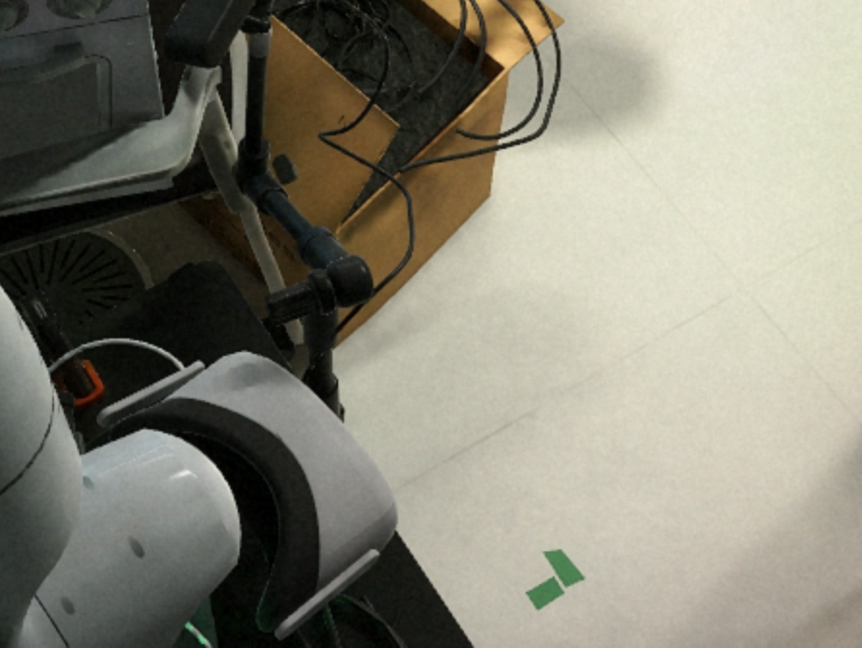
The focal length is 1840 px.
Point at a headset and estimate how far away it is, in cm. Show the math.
Pixel: (294, 459)
Edge pixels: (178, 373), (349, 584)
Span in pixels = √((349 - 178)² + (584 - 373)²) = 272 px
Real span ≈ 20.4 cm
Depth = focal length × real span / span in pixels = 1840 × 20.4 / 272 = 138.0 cm
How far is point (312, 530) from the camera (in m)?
1.271
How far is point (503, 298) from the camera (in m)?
2.381
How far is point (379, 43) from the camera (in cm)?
223.8
